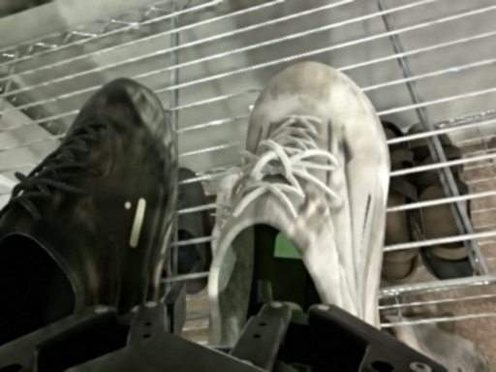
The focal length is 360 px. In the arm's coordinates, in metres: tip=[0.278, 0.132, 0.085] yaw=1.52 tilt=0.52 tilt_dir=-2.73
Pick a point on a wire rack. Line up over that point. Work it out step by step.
Wire rack: at (403, 290)
Spot straight below the gripper: (233, 304)
Offset right in the picture: about 0.105 m
Offset up in the picture: about 0.015 m
Picture right, in the arm's axes = (cos(yaw), sin(yaw)) = (cos(1.52), sin(1.52)) = (0.051, 0.999)
Picture up, in the arm's axes = (-sin(yaw), cos(yaw)) = (-0.999, 0.051)
Move = offset right * picture right + offset up * picture up = 0.105 * (0.051, 0.999) + 0.015 * (-0.999, 0.051) = (-0.010, 0.106) m
Target = tip + move = (0.278, 0.132) + (-0.010, 0.106) = (0.268, 0.238) m
Length of the move = sqrt((-0.010)^2 + 0.106^2) = 0.106 m
Lined up already (within 0.02 m)? 0.106 >= 0.02, so no
